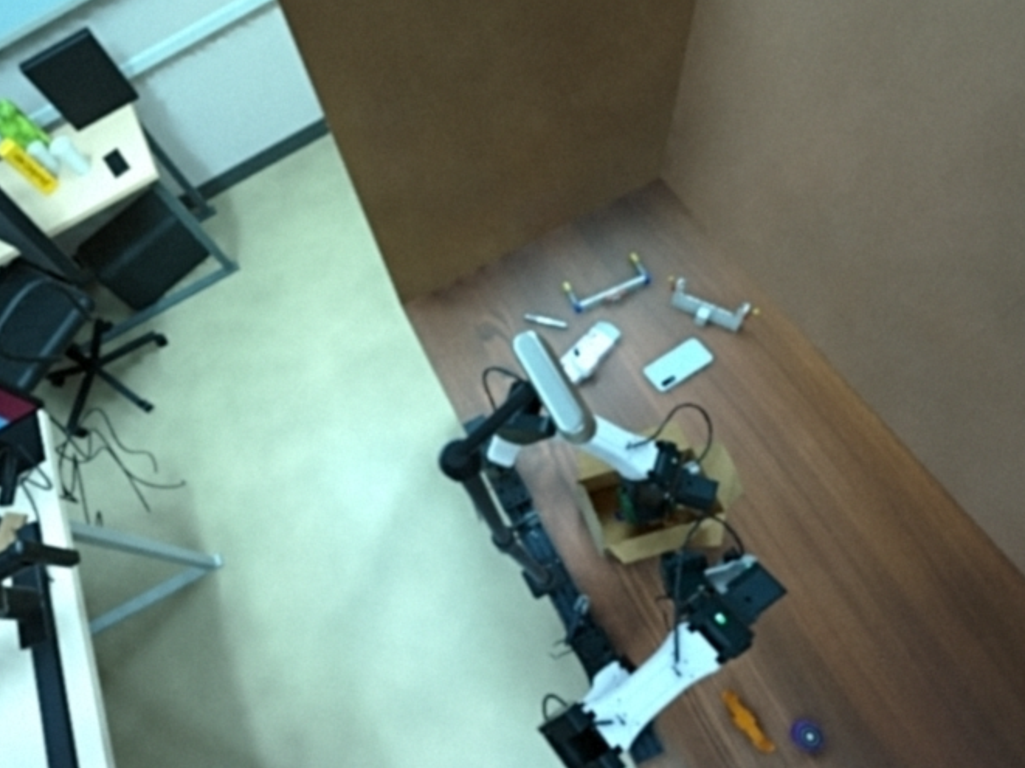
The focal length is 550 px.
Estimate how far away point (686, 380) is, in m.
1.297
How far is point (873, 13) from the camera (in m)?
0.805
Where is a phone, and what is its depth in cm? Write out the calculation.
Pixel: (683, 356)
Opposite edges: (651, 382), (703, 348)
Span in the image = sqrt((703 - 651)^2 + (382 - 348)^2) = 62 px
Real span: about 14.9 cm
Distance = focal length * real span / span in the image = 550 * 14.9 / 62 = 132.2 cm
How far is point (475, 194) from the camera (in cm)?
129.4
